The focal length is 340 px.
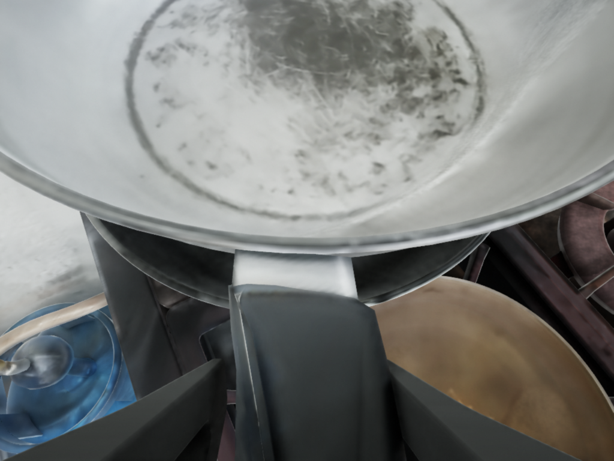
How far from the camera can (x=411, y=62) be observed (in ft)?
0.75

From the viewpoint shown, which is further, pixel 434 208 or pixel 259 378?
pixel 434 208

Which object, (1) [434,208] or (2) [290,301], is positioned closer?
(2) [290,301]

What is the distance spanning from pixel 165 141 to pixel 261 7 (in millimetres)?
129

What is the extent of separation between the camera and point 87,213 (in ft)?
0.28

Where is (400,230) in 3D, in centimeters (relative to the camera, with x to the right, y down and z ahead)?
(4.4, 0.0, 15.9)

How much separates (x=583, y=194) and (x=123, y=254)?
0.20 m

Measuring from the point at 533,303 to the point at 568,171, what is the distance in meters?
0.22

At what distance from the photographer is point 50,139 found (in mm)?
153

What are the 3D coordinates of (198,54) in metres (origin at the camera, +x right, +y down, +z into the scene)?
(-0.073, -0.118, 0.227)

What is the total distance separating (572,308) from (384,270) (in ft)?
0.54

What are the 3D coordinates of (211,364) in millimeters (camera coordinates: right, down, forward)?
(-22, 31, 78)

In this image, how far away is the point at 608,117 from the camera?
5.33 inches

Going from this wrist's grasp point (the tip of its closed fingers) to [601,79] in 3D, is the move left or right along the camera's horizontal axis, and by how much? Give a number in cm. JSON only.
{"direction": "right", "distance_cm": 13.9}

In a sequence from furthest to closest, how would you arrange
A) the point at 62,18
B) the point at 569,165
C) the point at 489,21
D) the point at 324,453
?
the point at 489,21 → the point at 62,18 → the point at 569,165 → the point at 324,453

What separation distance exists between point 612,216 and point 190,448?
0.58 meters

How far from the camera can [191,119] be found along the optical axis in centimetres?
20.6

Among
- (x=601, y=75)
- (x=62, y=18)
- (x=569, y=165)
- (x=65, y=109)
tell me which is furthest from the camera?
(x=62, y=18)

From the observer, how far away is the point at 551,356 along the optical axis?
0.25m

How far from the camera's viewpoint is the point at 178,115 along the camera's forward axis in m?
0.21

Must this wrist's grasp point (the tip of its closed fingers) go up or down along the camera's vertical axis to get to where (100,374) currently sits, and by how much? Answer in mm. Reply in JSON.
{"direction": "down", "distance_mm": 227}

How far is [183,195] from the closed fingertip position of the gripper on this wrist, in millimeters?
129

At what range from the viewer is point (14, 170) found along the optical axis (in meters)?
0.09

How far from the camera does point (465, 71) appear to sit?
0.739ft

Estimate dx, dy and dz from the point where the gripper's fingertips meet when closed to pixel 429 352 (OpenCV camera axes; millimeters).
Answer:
(94, 54, 170)

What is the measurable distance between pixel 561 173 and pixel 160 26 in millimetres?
256
